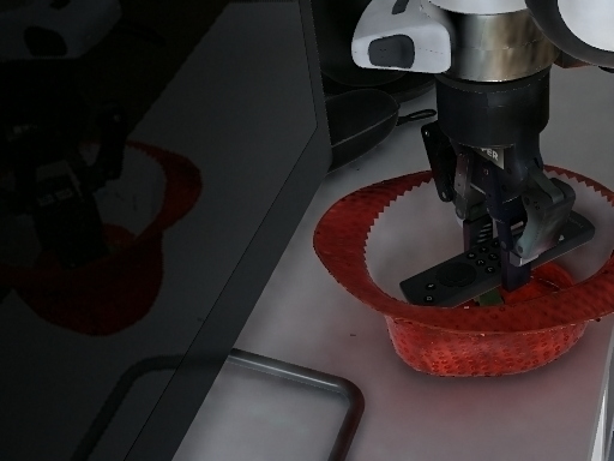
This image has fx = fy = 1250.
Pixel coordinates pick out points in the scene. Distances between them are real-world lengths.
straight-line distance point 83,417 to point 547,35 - 33 centimeters.
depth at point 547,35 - 67 centimeters.
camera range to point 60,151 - 66 centimeters.
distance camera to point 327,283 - 102 centimeters.
